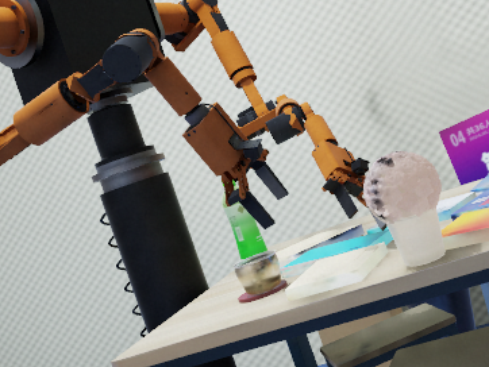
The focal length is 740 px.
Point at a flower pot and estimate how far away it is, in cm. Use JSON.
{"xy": [409, 199], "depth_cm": 106.3}
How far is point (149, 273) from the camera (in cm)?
156.9
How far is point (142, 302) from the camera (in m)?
1.588
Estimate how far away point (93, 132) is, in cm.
161.3
